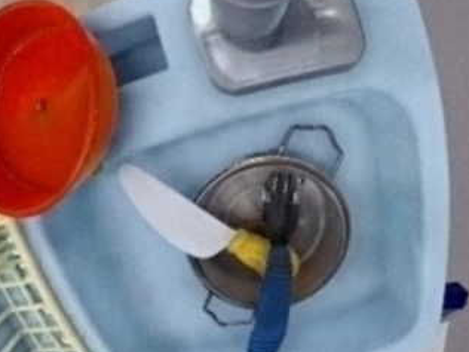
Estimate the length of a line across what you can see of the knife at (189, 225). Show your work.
True size ≈ 2.6 cm
Endpoints: (177, 247), (200, 208)
Size in the image = √((200 − 177)² + (247 − 208)²) = 45 px
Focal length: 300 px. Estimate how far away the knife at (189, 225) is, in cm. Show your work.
Depth = focal length × true size ÷ size in the image = 300 × 2.6 ÷ 45 = 17.3 cm
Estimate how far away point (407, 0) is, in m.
0.113
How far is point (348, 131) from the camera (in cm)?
18.8
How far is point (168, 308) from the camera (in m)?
0.223
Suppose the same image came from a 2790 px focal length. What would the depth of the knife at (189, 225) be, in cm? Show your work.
Depth = focal length × true size ÷ size in the image = 2790 × 2.6 ÷ 45 = 161.2 cm
